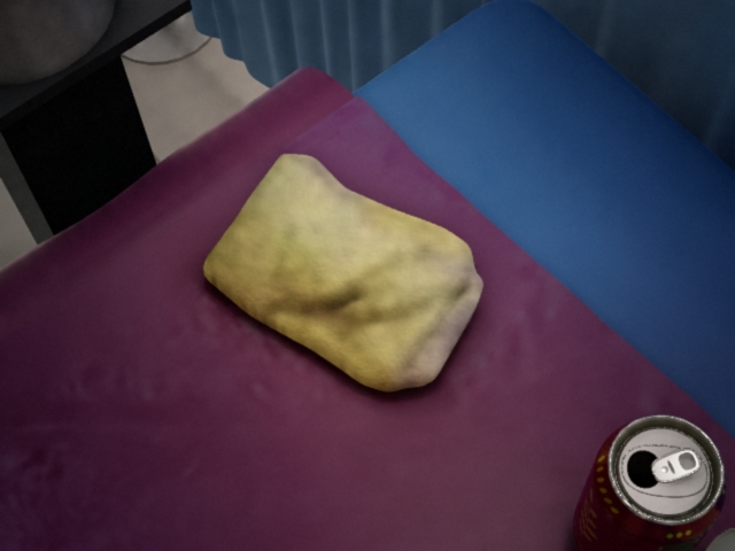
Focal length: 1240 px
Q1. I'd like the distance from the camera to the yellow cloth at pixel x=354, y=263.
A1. About 74.2 centimeters from the camera.

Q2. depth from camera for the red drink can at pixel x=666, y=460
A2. Somewhere near 60.2 centimeters.

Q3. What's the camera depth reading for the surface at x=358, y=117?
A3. Estimated at 83.8 centimeters.

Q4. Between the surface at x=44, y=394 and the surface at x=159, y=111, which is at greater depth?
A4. My answer is the surface at x=159, y=111.

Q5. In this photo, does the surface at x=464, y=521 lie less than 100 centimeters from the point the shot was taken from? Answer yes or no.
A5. Yes.

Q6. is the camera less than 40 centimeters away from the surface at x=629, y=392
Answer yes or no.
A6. No.

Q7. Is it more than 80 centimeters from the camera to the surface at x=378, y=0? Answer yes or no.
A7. Yes.

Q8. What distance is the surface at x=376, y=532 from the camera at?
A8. Somewhere near 70.4 centimeters.

